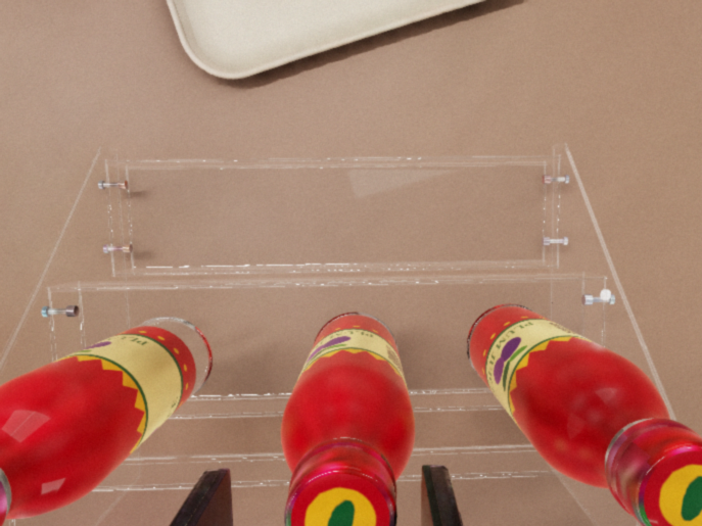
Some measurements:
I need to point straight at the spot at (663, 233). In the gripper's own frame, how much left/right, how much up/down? In gripper coordinates, pointing the fingers straight at the spot at (663, 233) calls for a shift of 22.6 cm to the right and 7.0 cm up.
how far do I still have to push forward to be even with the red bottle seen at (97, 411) 4.0 cm along the approach axis.
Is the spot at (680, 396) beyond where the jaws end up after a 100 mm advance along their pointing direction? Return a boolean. true
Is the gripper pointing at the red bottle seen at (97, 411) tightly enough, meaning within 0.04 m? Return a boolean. false
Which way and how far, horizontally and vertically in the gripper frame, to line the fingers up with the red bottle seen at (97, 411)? Go 8.1 cm to the left and 1.2 cm up.
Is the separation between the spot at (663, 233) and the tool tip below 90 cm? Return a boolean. true
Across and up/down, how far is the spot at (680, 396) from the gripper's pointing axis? Aligning the claw with the spot at (680, 396) in the gripper frame takes 24.5 cm to the right and 5.2 cm down.
